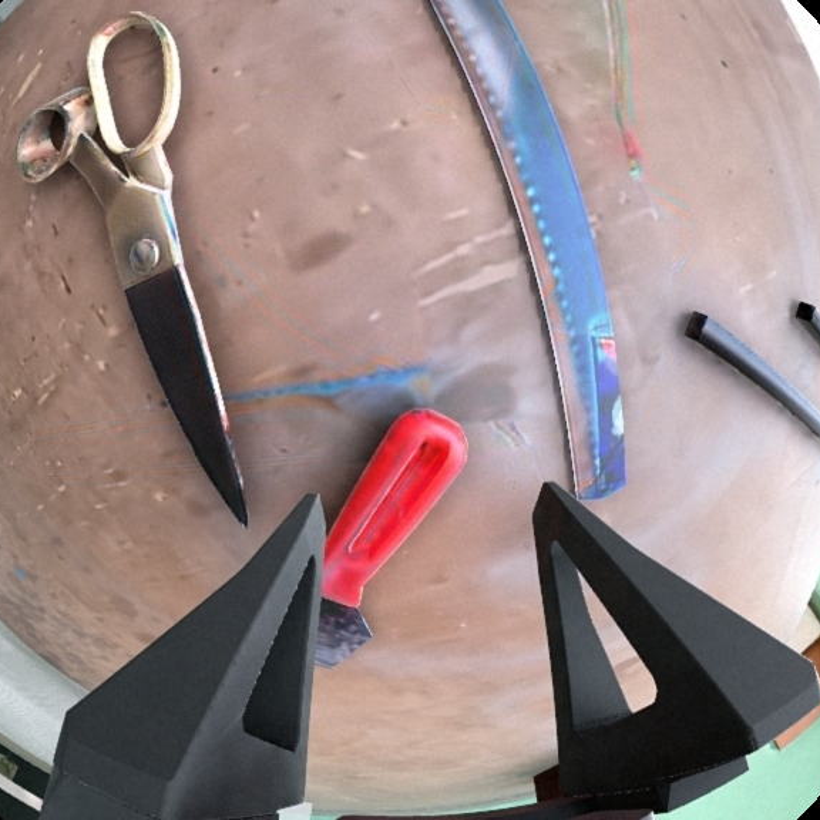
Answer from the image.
* **gap fingertips the scissors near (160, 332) (cm):** 11
* **sideways alignment to point (281, 511) (cm; count right as positive):** -6
* **the long flat blue strip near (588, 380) L-R distance from jaws (cm; positive means right):** +6
* **the red handled scraper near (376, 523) left or right of hand:** left
* **jaw tips to the red handled scraper forward along the gripper's pointing direction (cm):** 3
* **fingertips to the long flat blue strip along approach axis (cm):** 5
